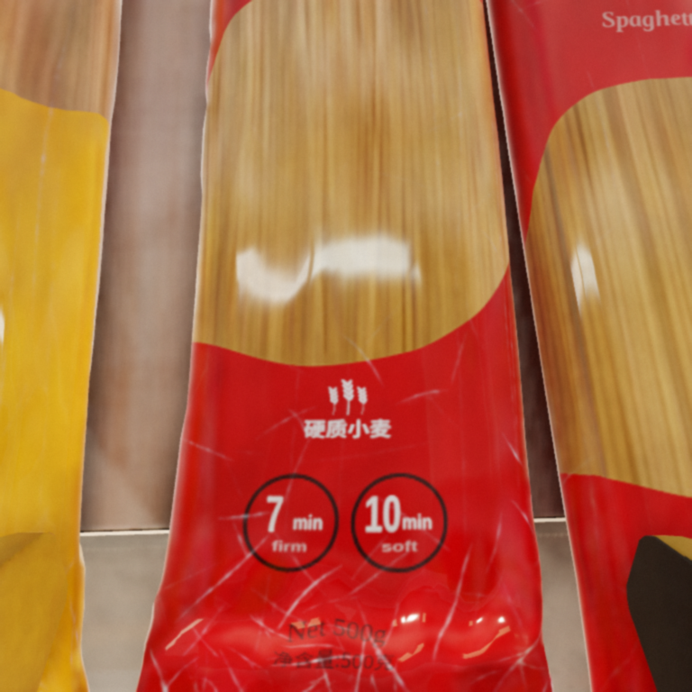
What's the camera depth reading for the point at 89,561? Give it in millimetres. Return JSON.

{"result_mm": 204}

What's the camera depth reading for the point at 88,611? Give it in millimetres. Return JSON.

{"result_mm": 199}

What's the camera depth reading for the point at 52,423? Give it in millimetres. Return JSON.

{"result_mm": 130}

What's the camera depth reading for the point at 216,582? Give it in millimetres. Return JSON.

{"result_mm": 123}

